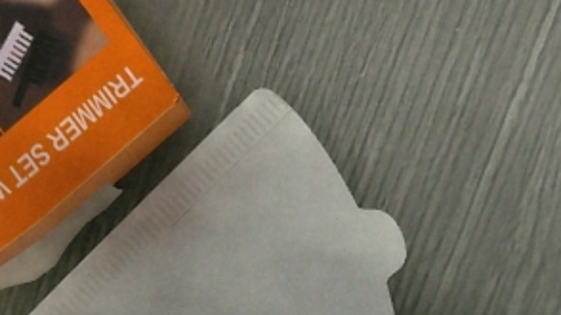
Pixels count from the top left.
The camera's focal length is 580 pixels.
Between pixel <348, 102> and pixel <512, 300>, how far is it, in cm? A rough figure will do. 6
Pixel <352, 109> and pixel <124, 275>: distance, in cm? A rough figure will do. 7
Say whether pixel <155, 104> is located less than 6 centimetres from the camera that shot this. no
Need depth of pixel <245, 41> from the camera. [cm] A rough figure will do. 15
